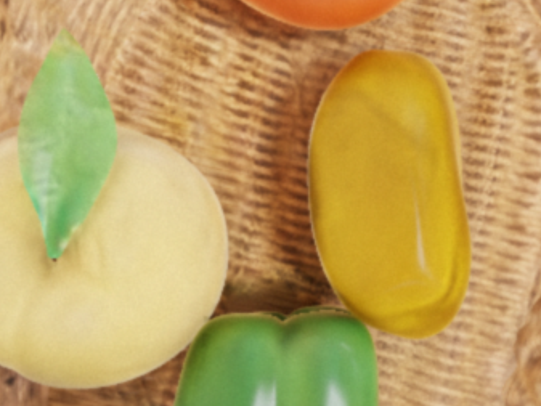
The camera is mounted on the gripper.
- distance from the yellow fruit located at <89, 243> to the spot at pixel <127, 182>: 1.8 centimetres
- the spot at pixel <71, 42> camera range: 12.4 centimetres
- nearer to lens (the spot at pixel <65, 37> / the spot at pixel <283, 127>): the spot at pixel <65, 37>
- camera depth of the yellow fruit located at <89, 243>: 13.6 centimetres
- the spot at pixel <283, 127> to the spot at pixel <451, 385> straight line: 11.6 centimetres
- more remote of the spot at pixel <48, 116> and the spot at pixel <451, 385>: the spot at pixel <451, 385>
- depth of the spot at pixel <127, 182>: 13.7 centimetres
